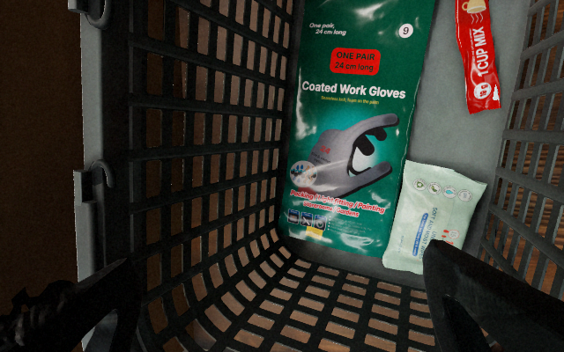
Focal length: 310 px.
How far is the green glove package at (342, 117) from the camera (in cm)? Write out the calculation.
True size ≈ 13.4 cm
Edges: (292, 108), (411, 130)
Size in the image = sqrt((411 - 292)^2 + (130 - 108)^2) = 121 px
Distance = focal length * true size / size in the image = 310 * 13.4 / 121 = 34.3 cm
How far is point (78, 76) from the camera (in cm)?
34.9
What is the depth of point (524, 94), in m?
0.27
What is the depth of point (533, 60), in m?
0.26
